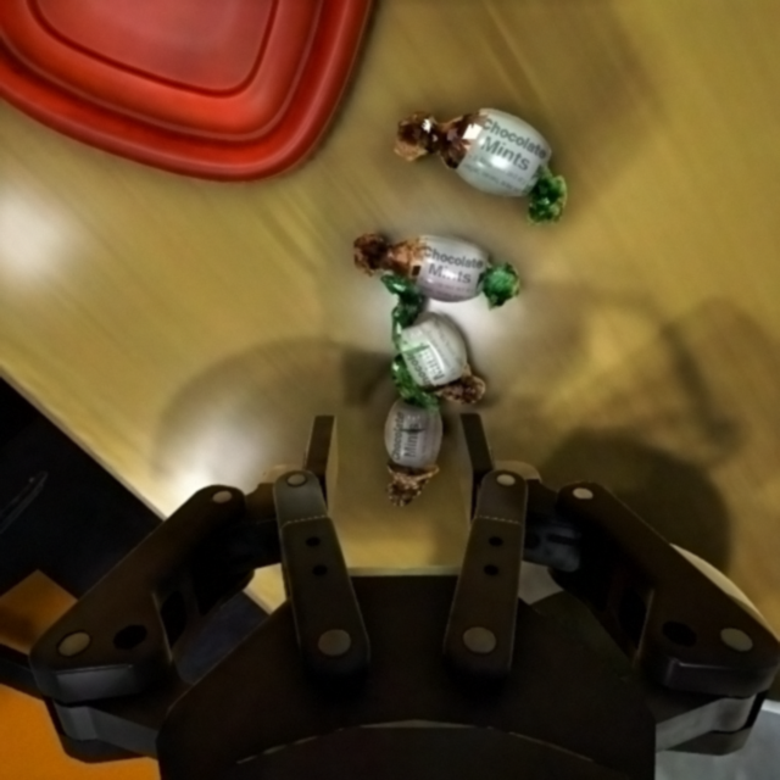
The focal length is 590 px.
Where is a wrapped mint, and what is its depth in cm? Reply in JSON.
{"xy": [410, 435], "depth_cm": 20.1}
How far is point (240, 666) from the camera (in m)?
0.106
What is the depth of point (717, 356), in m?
0.205
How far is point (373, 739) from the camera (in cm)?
6.7
